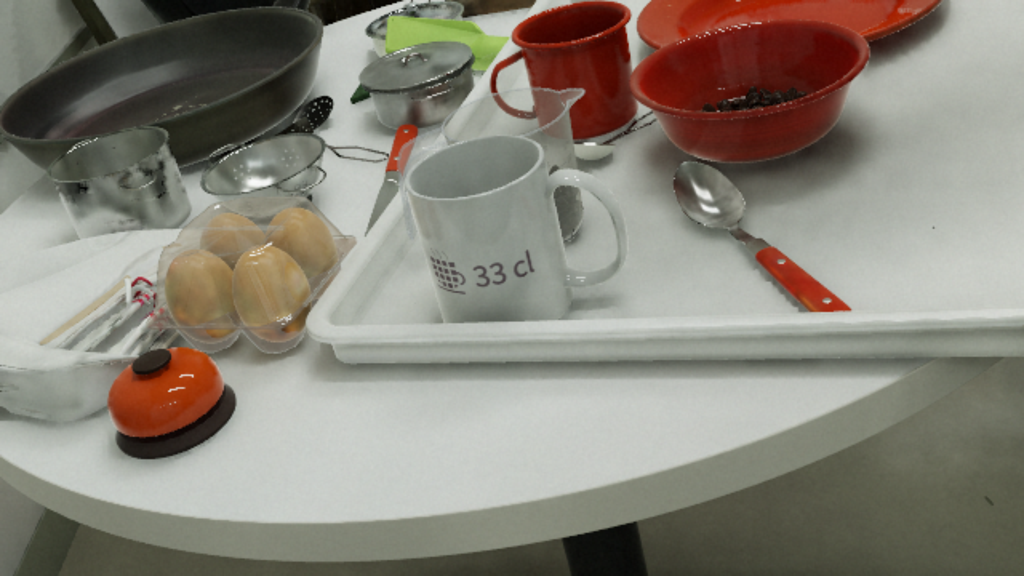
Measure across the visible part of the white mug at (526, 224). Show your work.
Actual size ≈ 11.3 cm
Edges: (424, 254), (615, 199)
Apparent size = √((615 − 424)² + (254 − 199)²) = 199 px
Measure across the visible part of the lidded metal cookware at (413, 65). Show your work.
Actual size ≈ 10.0 cm
Edges: (358, 79), (471, 51)
Apparent size = √((471 − 358)² + (79 − 51)²) = 116 px
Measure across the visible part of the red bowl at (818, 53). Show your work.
Actual size ≈ 13.8 cm
Edges: (653, 111), (863, 69)
Apparent size = √((863 − 653)² + (111 − 69)²) = 214 px
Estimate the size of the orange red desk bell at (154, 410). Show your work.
Actual size ≈ 7.1 cm
Edges: (115, 437), (218, 368)
Apparent size = √((218 − 115)² + (437 − 368)²) = 124 px
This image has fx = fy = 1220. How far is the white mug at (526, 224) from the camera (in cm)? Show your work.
Distance = focal length × actual size ÷ apparent size = 1220 × 11.3 ÷ 199 = 69.3 cm
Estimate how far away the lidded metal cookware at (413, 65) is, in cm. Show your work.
Distance = focal length × actual size ÷ apparent size = 1220 × 10.0 ÷ 116 = 105.2 cm
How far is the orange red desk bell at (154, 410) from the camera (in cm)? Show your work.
Distance = focal length × actual size ÷ apparent size = 1220 × 7.1 ÷ 124 = 69.9 cm
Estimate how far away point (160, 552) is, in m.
1.787
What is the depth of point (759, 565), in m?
1.515
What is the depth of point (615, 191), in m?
0.839
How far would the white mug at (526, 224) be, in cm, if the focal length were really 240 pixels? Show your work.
Distance = focal length × actual size ÷ apparent size = 240 × 11.3 ÷ 199 = 13.6 cm
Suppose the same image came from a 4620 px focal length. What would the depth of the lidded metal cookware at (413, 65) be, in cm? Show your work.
Distance = focal length × actual size ÷ apparent size = 4620 × 10.0 ÷ 116 = 398.3 cm
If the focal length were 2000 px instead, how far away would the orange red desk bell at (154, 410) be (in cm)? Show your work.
Distance = focal length × actual size ÷ apparent size = 2000 × 7.1 ÷ 124 = 114.5 cm
